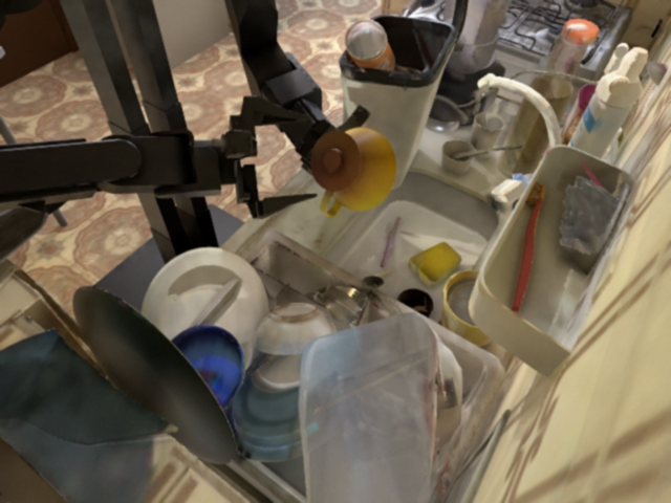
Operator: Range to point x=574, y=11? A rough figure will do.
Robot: 56 in
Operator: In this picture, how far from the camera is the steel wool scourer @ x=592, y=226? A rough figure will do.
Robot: 20 in
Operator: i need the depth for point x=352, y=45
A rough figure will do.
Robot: 31 in
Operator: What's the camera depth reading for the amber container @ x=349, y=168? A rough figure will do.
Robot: 25 in
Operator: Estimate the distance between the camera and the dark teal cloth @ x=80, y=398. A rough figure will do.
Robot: 21 in
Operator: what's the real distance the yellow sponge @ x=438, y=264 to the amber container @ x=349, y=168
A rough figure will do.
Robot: 20 in
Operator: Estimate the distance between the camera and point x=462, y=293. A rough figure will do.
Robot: 32 in
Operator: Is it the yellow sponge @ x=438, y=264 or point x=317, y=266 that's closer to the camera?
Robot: point x=317, y=266
